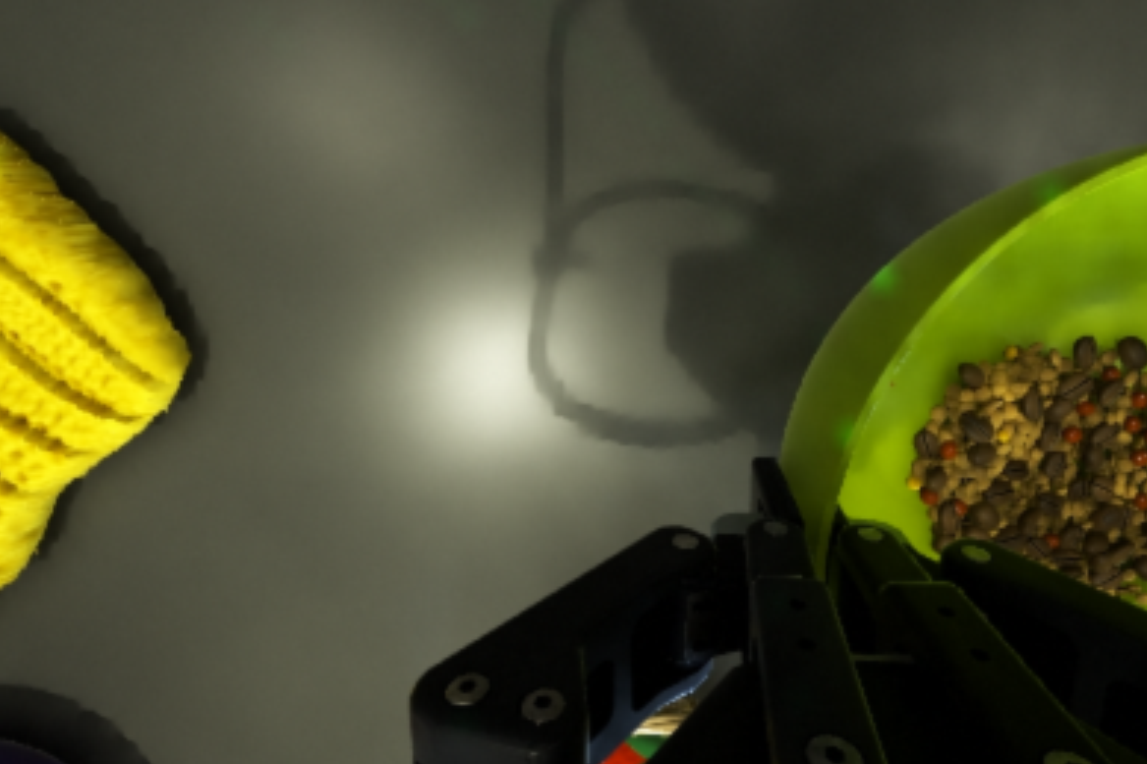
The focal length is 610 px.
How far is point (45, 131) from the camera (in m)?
0.233
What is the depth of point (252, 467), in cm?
25.7
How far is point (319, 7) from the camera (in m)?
0.230
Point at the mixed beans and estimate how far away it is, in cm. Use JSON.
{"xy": [1021, 476], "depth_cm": 22.0}
